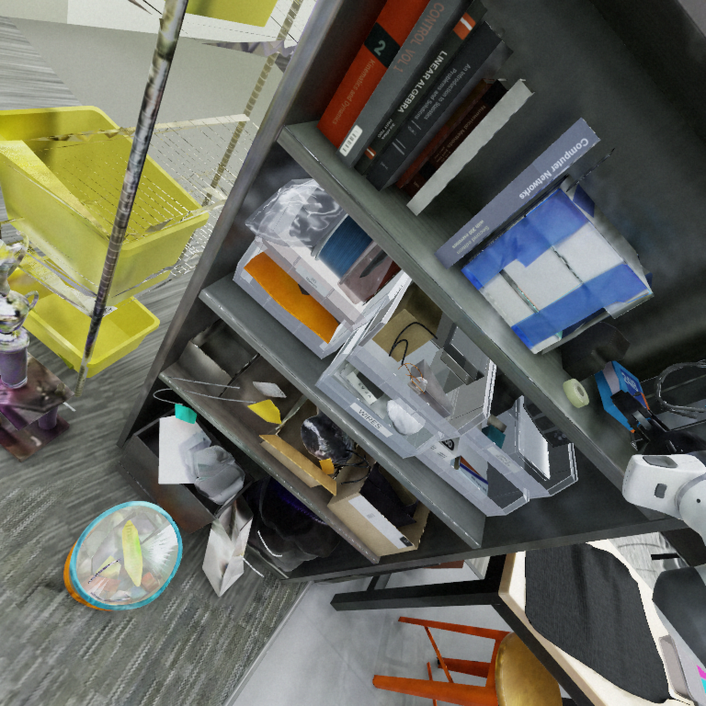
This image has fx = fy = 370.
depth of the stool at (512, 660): 129.3 cm.
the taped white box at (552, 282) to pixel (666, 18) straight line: 30.1 cm.
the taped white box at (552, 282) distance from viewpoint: 56.7 cm.
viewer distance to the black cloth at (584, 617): 113.5 cm.
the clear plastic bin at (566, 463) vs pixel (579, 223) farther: The clear plastic bin at (566, 463).
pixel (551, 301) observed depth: 58.0 cm.
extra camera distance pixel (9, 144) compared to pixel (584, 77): 16.7 cm.
